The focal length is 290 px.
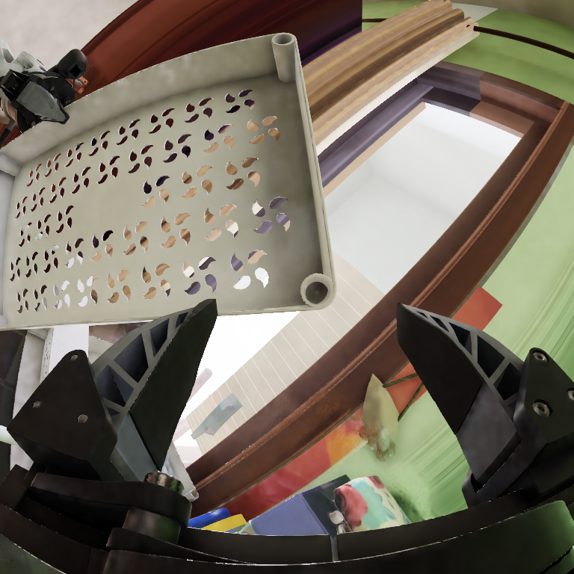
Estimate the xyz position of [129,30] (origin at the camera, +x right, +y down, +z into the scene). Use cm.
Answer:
(-32.5, -53.1, 37.3)

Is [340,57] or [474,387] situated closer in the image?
[474,387]

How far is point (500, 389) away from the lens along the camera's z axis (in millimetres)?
72

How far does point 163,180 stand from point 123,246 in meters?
0.776

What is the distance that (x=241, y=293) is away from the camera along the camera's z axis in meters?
0.190

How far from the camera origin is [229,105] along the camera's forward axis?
20.3 centimetres

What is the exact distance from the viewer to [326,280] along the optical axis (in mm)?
143

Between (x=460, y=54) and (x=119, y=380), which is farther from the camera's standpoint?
(x=460, y=54)

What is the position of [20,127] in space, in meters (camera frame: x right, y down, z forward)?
(-0.296, -0.177, 0.191)

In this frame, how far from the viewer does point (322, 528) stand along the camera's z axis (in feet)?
0.678

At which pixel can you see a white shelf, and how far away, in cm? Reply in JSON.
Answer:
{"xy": [285, 174], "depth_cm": 19.3}

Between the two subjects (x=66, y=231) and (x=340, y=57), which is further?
(x=340, y=57)

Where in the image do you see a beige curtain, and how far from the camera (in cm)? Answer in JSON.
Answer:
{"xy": [353, 72], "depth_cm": 54.1}

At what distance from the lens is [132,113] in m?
0.213

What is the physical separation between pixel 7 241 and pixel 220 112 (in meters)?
0.281

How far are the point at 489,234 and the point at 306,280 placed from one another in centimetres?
40.4

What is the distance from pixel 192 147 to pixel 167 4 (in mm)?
549

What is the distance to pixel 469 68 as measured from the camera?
1.796 ft

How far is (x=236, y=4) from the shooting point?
47.4 centimetres
